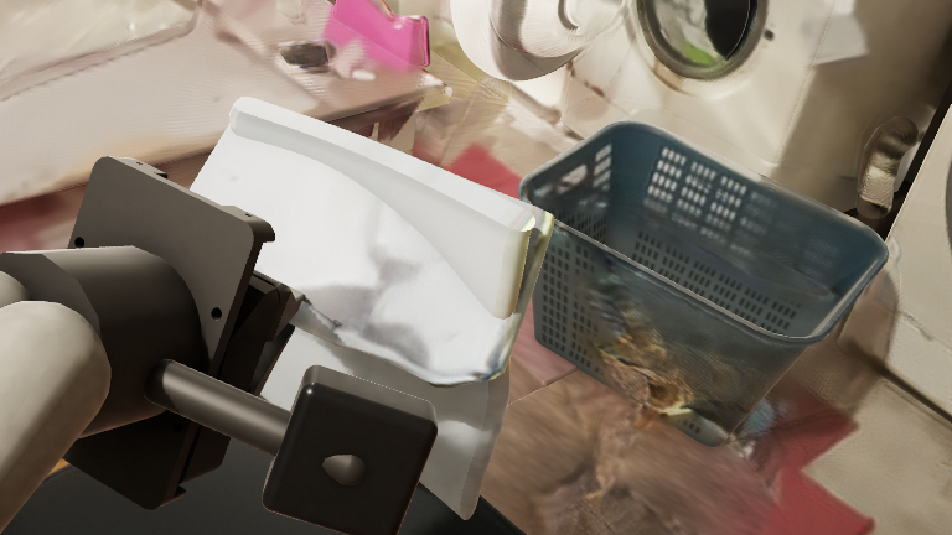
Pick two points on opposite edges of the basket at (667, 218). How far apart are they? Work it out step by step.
Real size ≈ 53.9 cm
Edge pixels: (525, 177), (808, 349)
Apparent size = √((808 − 525)² + (349 − 177)²) = 331 px
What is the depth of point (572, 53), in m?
2.134
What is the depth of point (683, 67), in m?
2.045
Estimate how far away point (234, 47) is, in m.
1.728
